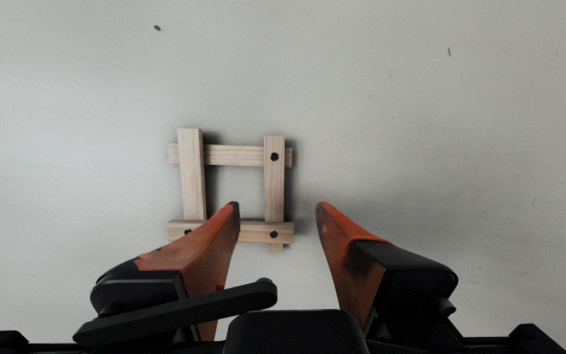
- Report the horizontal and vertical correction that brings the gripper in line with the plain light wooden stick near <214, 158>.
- Left by 5.8 cm / up by 2.6 cm.
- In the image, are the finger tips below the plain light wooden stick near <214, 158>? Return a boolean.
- True.
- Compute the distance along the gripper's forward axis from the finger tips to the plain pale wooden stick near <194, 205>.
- 2.9 cm.
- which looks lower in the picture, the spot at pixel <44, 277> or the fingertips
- The spot at pixel <44, 277>.
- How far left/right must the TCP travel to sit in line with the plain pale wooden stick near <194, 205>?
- Left by 7.6 cm.
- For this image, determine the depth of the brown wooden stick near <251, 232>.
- 14.9 cm.
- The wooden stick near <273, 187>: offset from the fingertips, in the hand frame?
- Left by 0.6 cm / up by 0.3 cm / forward by 3.3 cm.
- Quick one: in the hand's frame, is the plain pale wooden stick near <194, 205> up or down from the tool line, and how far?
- Down by 1.2 cm.
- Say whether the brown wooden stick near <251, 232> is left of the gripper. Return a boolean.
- True
